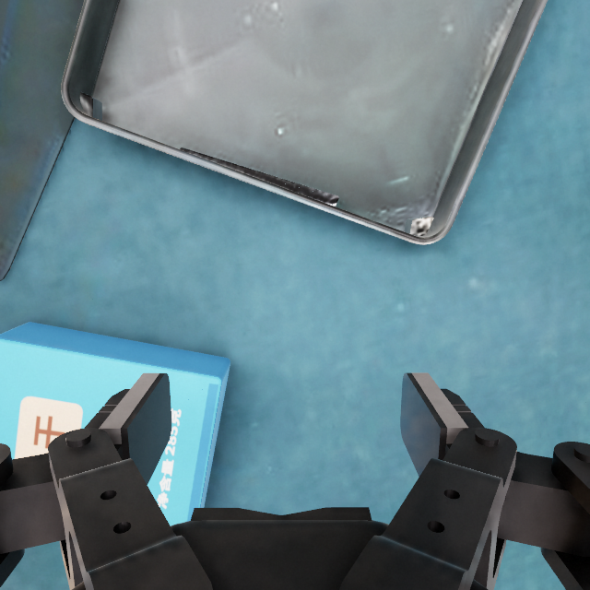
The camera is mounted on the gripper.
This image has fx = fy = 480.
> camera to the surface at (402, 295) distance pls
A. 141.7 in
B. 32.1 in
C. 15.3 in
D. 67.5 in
C
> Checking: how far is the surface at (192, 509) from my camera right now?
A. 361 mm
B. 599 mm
A
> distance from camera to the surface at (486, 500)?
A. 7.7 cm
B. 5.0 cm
A
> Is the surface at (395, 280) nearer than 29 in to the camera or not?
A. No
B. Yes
B
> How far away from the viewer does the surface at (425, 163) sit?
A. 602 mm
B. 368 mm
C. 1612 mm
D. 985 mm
B
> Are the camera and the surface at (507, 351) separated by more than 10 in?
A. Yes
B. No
A
